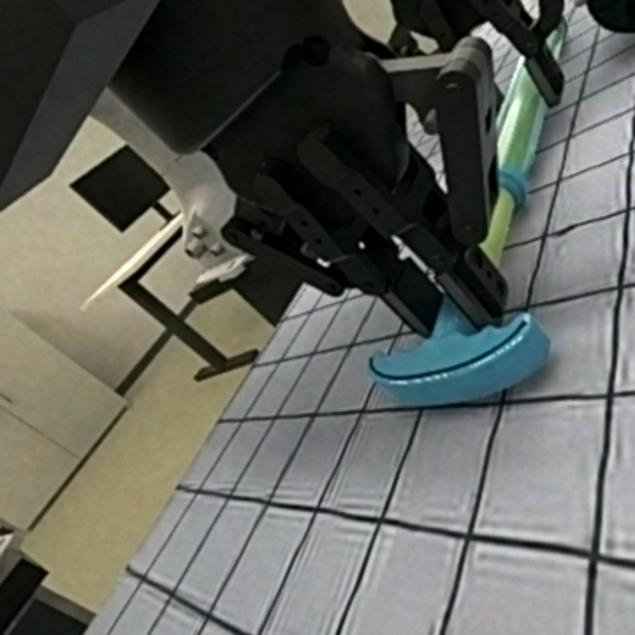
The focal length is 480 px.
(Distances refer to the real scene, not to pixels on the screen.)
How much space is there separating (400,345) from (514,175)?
0.108 m

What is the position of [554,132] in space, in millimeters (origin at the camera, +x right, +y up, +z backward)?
(158, 123, -290)

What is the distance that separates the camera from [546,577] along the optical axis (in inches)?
4.96

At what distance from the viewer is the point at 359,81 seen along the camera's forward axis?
131 millimetres

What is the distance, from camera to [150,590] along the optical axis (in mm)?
267

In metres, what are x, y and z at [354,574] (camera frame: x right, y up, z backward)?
(0.015, -0.086, -0.175)

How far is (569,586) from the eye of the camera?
121 mm

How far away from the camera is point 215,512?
27.3 centimetres

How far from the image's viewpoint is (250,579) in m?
0.214

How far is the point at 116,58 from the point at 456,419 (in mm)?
159

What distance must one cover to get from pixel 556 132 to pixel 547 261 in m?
0.133

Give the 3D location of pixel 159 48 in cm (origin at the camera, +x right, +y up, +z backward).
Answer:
(-3.9, 7.0, -12.3)

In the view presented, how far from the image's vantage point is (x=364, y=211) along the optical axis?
160mm

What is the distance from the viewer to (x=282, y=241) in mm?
207

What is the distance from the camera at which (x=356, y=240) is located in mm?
187

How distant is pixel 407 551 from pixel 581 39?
1.404 feet

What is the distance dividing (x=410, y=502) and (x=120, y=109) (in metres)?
0.516
